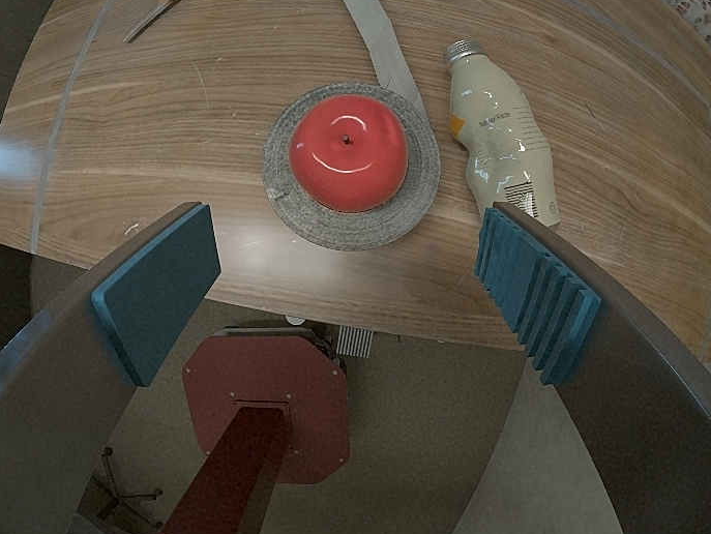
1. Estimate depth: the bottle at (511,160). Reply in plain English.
The bottle at (511,160) appears at a camera distance of 0.200 m.
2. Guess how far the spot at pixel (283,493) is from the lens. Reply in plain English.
The depth of the spot at pixel (283,493) is 1.198 m.
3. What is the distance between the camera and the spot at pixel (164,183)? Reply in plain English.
Measured from the camera, the spot at pixel (164,183) is 0.259 m away.
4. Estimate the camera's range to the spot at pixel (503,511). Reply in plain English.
The scene depth at the spot at pixel (503,511) is 0.944 m.
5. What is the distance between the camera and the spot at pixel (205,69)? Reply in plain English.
The camera is separated from the spot at pixel (205,69) by 0.252 m.
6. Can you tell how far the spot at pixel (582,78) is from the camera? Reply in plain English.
The picture puts the spot at pixel (582,78) at a depth of 0.259 m.
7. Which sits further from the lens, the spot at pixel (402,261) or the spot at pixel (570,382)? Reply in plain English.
Between the spot at pixel (570,382) and the spot at pixel (402,261), the more distant from the lens is the spot at pixel (402,261).
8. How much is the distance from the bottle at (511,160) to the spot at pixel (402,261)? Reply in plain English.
A string stretched from the bottle at (511,160) to the spot at pixel (402,261) would measure 0.124 m.
